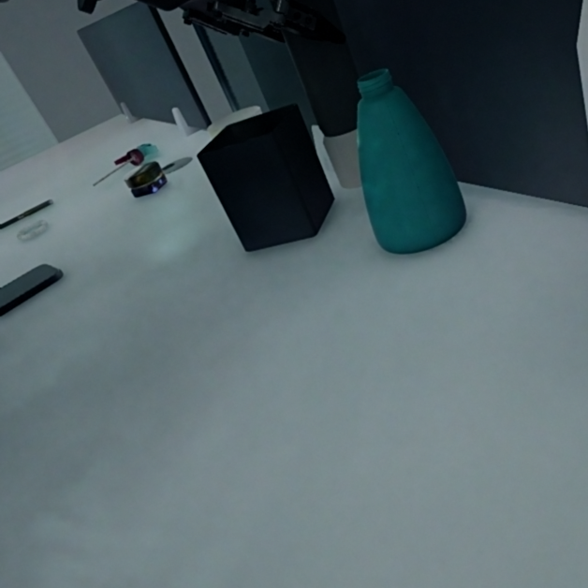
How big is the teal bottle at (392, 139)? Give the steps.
Actual size ≈ 14.6 cm
Edge pixels: (370, 73), (429, 248)
Size in pixels = √((429 − 370)² + (248 − 73)²) = 185 px
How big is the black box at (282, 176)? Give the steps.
Actual size ≈ 11.4 cm
Edge pixels: (220, 201), (320, 161)
Size in pixels = √((320 − 220)² + (201 − 161)²) = 108 px
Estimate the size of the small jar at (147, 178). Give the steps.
Actual size ≈ 5.8 cm
Edge pixels: (129, 188), (162, 171)
Size in pixels = √((162 − 129)² + (188 − 171)²) = 37 px
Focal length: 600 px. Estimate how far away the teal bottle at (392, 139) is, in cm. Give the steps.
Distance from the camera = focal length × actual size ÷ size in pixels = 600 × 14.6 ÷ 185 = 47.4 cm
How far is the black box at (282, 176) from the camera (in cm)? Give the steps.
Distance from the camera = focal length × actual size ÷ size in pixels = 600 × 11.4 ÷ 108 = 63.3 cm
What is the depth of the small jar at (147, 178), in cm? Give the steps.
Distance from the camera = focal length × actual size ÷ size in pixels = 600 × 5.8 ÷ 37 = 94.1 cm
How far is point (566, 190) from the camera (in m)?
0.445
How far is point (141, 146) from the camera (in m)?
1.204
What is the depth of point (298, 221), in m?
0.593
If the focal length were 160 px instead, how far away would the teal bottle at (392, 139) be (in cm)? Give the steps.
Distance from the camera = focal length × actual size ÷ size in pixels = 160 × 14.6 ÷ 185 = 12.6 cm
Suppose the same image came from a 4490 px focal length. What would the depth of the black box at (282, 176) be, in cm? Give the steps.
Distance from the camera = focal length × actual size ÷ size in pixels = 4490 × 11.4 ÷ 108 = 473.9 cm
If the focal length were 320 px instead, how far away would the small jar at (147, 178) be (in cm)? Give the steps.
Distance from the camera = focal length × actual size ÷ size in pixels = 320 × 5.8 ÷ 37 = 50.2 cm
